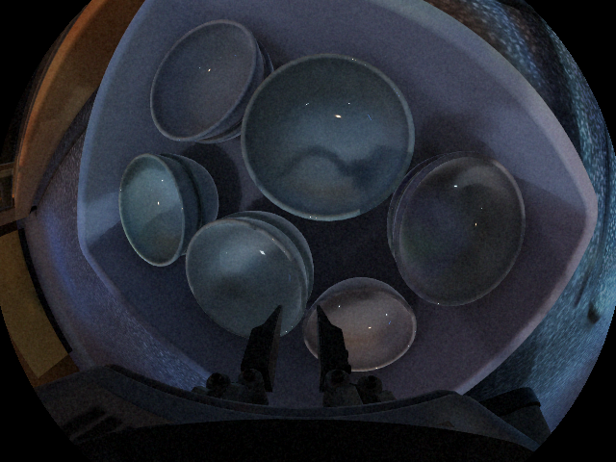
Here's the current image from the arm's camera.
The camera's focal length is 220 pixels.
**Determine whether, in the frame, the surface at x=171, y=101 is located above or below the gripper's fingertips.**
Above.

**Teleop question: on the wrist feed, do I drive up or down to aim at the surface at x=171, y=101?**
Up.

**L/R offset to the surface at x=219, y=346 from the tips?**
Left: 79 mm.

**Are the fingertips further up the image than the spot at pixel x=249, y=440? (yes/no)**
Yes.

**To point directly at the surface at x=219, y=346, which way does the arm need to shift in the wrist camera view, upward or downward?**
Down.

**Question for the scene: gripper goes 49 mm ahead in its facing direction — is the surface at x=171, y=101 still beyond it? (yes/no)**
Yes.

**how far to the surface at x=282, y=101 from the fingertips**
151 mm.

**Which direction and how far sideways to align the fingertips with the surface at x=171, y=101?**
Left: 127 mm.

